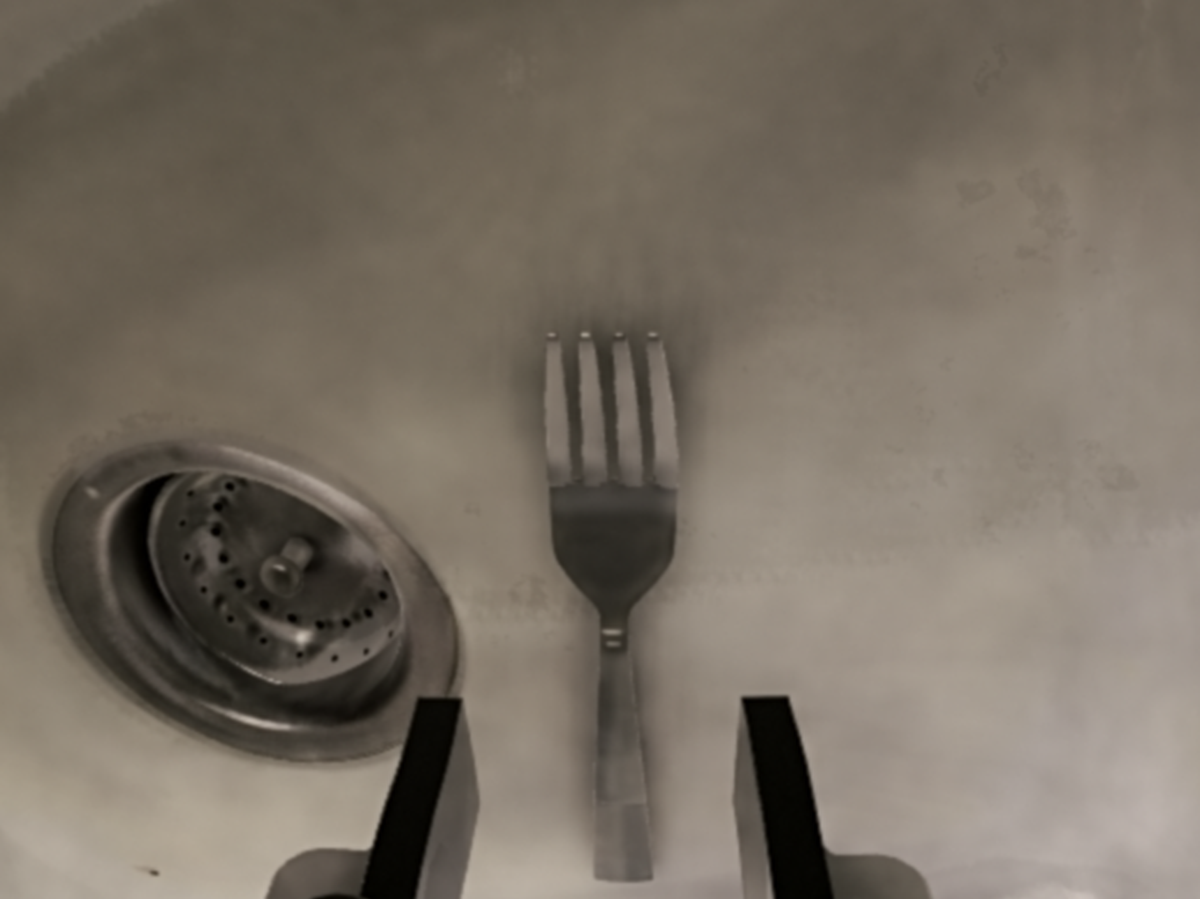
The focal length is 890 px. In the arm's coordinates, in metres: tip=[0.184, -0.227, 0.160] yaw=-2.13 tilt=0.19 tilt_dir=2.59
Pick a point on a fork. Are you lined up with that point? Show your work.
Fork: pixel (617, 520)
Where the gripper would land: (617, 492)
Error right in the image ≈ 0.000 m
Error up in the image ≈ -0.007 m
Image right, in the arm's axes = (cos(yaw), sin(yaw)) = (cos(-2.13), sin(-2.13)) = (-0.531, -0.848)
Image up, in the arm's axes = (-sin(yaw), cos(yaw)) = (0.848, -0.531)
Move = error right × image right + error up × image up = 0.000 × (-0.531, -0.848) + (-0.007) × (0.848, -0.531) = (-0.006, 0.004) m
Target = tip + move = (0.184, -0.227) + (-0.006, 0.004) = (0.178, -0.223) m
Distance to move = √((-0.006)² + 0.004²) = 0.007 m
Lined up (within 0.02 m)? 0.007 < 0.02, so yes
